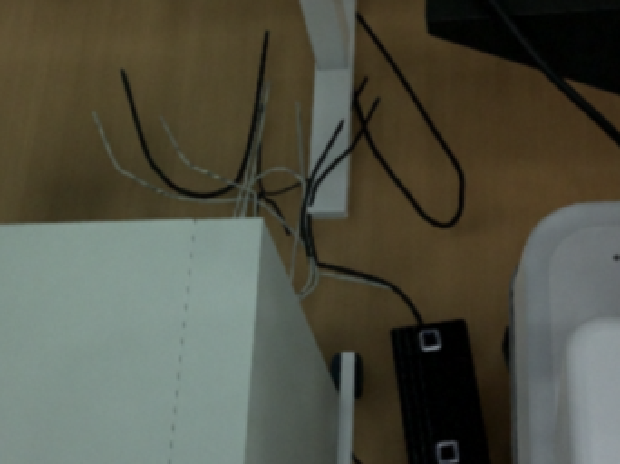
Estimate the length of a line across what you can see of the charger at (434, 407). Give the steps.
True size: about 10.3 cm
Endpoints: (401, 412), (480, 401)
Apparent size = sqrt((480 - 401)^2 + (412 - 401)^2) = 80 px
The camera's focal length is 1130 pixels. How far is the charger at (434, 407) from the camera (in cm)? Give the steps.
Distance = focal length * true size / apparent size = 1130 * 10.3 / 80 = 145.5 cm
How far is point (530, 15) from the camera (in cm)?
74.8
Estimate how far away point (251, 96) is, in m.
1.865
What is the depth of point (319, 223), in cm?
173.3
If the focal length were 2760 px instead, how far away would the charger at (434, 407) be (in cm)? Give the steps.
Distance = focal length * true size / apparent size = 2760 * 10.3 / 80 = 355.4 cm
